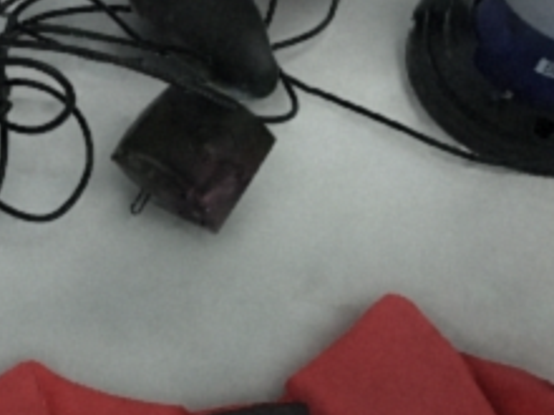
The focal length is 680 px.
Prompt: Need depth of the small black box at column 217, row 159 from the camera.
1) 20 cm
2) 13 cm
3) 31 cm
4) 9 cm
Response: 3)

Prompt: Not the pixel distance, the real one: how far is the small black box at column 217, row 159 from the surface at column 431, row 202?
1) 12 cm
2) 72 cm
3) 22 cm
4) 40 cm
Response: 1)

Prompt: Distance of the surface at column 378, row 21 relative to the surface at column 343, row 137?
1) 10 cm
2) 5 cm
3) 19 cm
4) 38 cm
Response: 1)

